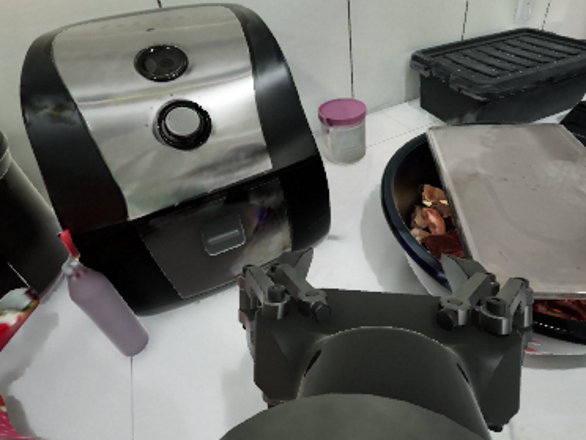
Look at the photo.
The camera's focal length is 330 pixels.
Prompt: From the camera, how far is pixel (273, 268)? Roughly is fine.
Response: Approx. 7 inches

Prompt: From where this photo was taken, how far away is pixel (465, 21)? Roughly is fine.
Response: Approx. 30 inches

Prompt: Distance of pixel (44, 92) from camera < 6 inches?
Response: Nope

